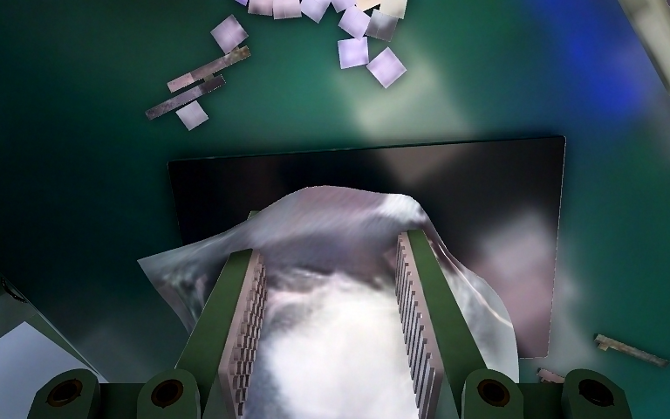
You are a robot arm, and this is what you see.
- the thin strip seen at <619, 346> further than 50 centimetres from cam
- No
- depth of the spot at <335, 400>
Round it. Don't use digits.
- Fourteen centimetres
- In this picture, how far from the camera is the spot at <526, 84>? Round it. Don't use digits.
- Nineteen centimetres
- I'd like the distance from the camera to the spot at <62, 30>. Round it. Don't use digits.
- Twenty centimetres
